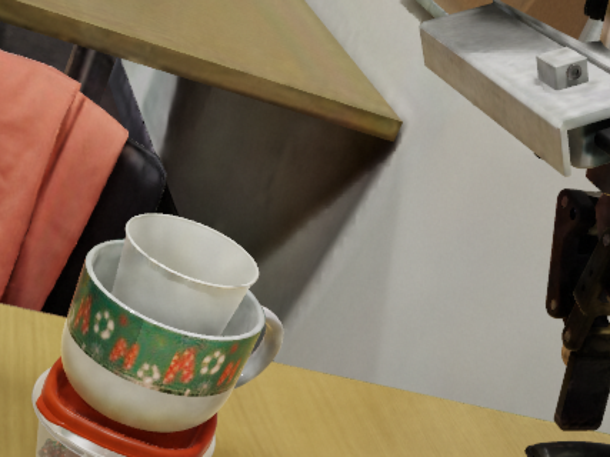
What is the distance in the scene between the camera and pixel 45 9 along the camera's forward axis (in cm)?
183.0

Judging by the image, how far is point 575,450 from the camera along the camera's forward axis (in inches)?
22.12

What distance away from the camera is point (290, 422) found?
1.073m

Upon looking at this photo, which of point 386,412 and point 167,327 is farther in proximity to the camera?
point 386,412

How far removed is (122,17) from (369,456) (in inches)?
41.87

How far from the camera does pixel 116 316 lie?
0.779 m

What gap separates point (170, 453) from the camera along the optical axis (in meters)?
0.812

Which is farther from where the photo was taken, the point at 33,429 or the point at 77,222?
the point at 77,222

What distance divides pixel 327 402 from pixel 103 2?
1044mm

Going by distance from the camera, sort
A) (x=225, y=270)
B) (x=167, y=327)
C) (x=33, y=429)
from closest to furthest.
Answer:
(x=167, y=327), (x=225, y=270), (x=33, y=429)

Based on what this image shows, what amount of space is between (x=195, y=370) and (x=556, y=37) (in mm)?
382

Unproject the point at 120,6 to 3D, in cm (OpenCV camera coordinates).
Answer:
(-28.4, -34.2, 200.5)

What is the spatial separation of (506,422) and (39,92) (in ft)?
1.871

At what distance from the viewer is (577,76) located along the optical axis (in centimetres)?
44.0

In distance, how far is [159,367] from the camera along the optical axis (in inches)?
30.87

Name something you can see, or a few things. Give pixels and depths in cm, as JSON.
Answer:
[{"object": "mug", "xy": [130, 367], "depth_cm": 78.5}]

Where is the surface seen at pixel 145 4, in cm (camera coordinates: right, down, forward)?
(-25.5, -35.6, 207.2)

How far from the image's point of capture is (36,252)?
1.337 m
